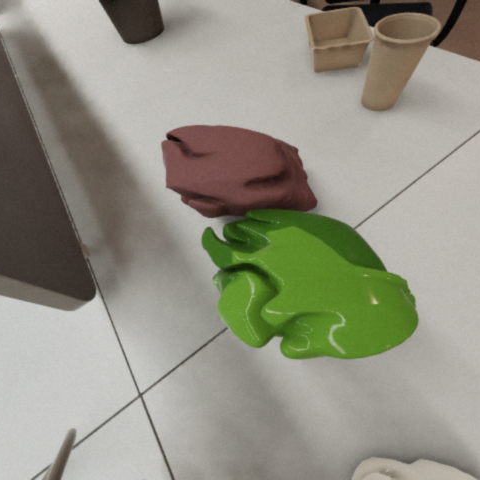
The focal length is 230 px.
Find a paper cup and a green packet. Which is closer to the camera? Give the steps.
Paper cup: pixel (413, 40), depth ≈ 27.8 cm
Green packet: pixel (332, 278), depth ≈ 14.2 cm
Compare the depths: 14.2 < 27.8
Closer: green packet
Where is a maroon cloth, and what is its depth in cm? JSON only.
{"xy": [226, 188], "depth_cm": 19.0}
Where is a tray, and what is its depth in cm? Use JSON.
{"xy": [329, 46], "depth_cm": 39.4}
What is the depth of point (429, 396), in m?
0.198
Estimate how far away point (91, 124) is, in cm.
46.3
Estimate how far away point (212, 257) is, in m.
0.190
